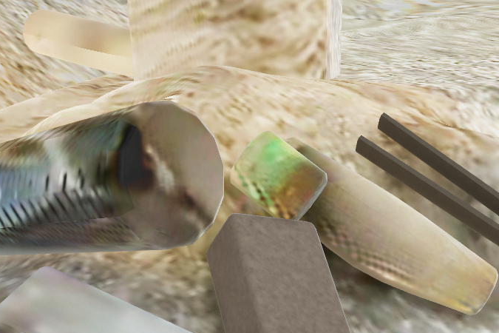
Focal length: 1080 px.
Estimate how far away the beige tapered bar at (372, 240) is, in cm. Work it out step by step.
Real span: about 3.6 cm
Opposite edges: (356, 268), (399, 199)
Span in the image = sqrt((399 - 356)^2 + (268 - 199)^2) = 81 px
Distance from the camera = focal length * real span / span in the image = 1080 * 3.6 / 81 = 48.0 cm
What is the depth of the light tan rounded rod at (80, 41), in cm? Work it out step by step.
Real span: about 4.1 cm
Opposite edges: (75, 63), (86, 18)
Span in the image = sqrt((86 - 75)^2 + (63 - 18)^2) = 46 px
Distance from the camera = focal length * real span / span in the image = 1080 * 4.1 / 46 = 96.3 cm
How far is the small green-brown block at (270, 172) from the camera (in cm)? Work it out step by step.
Real span: about 3.8 cm
Opposite edges: (242, 150), (311, 204)
Span in the image = sqrt((311 - 242)^2 + (204 - 150)^2) = 88 px
Distance from the camera = focal length * real span / span in the image = 1080 * 3.8 / 88 = 46.6 cm
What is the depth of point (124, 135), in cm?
37.6
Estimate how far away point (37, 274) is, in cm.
36.2
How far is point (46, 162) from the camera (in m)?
0.41
